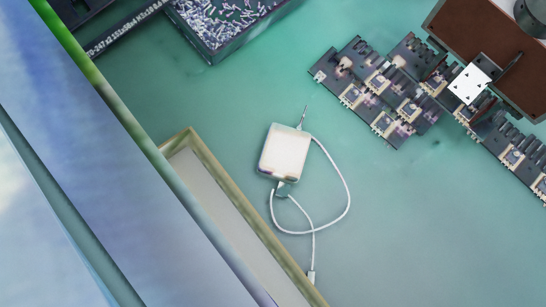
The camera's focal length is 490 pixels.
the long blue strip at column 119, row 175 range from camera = 27.6 cm.
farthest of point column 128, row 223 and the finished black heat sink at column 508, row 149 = The finished black heat sink at column 508, row 149.
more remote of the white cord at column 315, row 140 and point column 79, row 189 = The white cord at column 315, row 140.
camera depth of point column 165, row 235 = 27.0 cm.
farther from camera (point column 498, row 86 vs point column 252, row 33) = Point column 252, row 33.
